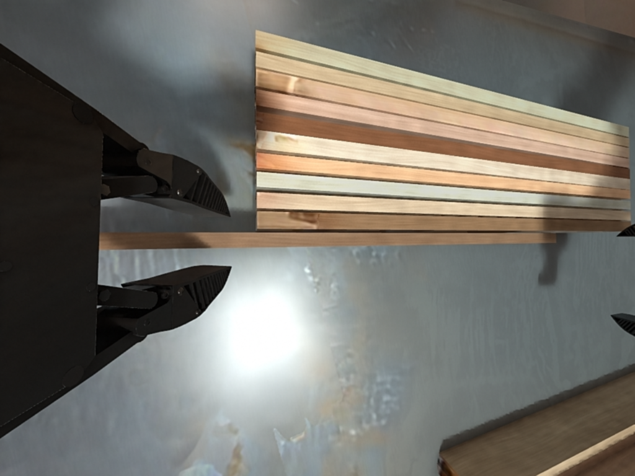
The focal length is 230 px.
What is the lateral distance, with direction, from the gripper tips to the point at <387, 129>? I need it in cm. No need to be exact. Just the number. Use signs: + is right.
14
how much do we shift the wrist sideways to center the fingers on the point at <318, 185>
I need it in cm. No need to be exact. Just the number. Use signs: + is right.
8
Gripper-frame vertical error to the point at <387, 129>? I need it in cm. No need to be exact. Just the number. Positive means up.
11
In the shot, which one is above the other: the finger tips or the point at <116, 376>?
the finger tips
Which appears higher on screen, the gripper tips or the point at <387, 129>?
the point at <387, 129>
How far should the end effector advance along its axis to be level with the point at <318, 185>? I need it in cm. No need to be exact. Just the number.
3
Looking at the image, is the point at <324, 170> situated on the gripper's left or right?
right
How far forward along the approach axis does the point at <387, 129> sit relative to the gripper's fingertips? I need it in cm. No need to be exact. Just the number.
6
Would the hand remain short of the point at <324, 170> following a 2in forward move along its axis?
no
